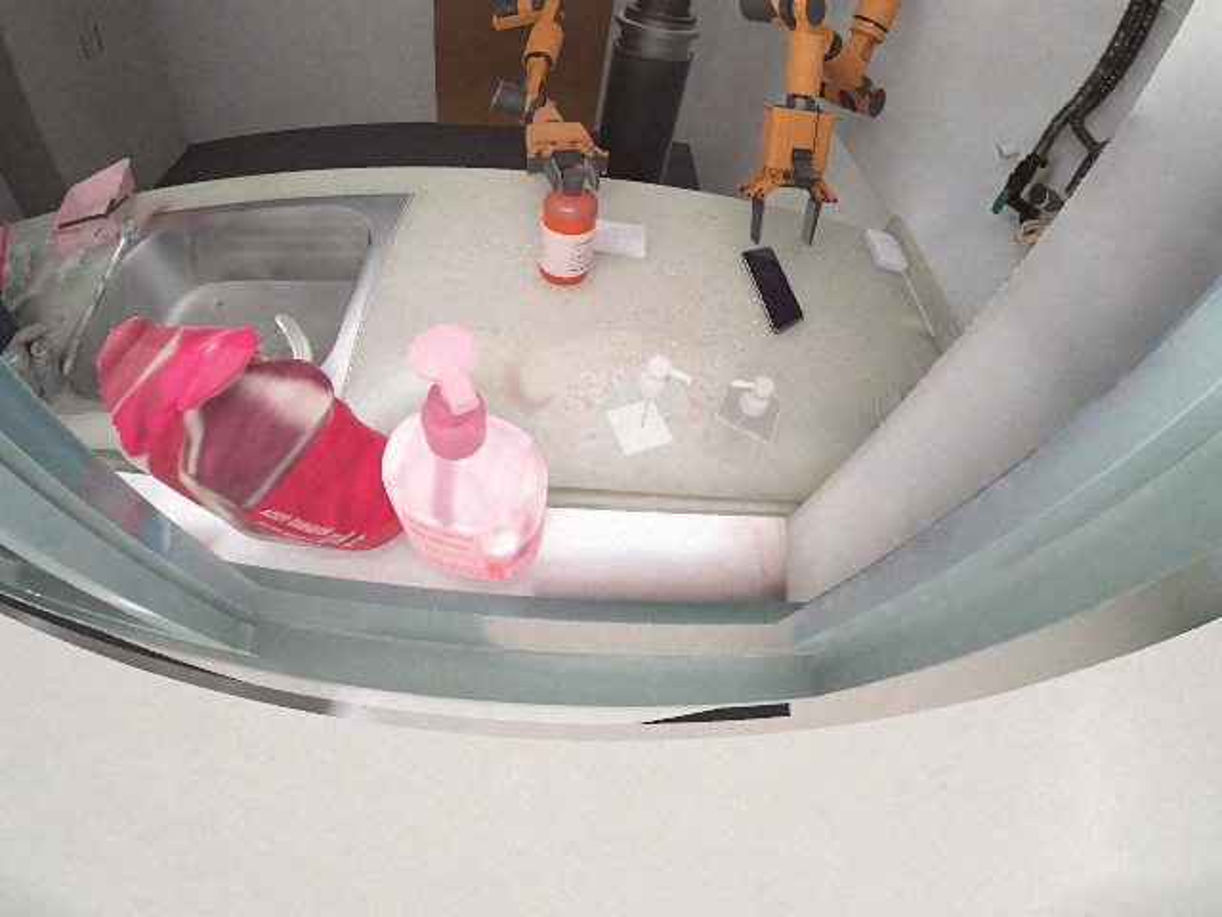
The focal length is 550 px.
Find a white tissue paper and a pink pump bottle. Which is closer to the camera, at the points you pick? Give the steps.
White tissue paper: at (615, 234), depth ~ 76.5 cm
Pink pump bottle: at (501, 518), depth ~ 32.7 cm
Compare the depths: 32.7 < 76.5
Closer to the camera: pink pump bottle
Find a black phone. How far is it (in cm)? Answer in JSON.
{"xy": [774, 285], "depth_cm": 74.8}
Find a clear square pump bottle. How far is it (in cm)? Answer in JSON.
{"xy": [629, 425], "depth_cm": 53.9}
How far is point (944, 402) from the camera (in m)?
0.29
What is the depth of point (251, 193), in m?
0.74
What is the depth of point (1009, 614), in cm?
20.4
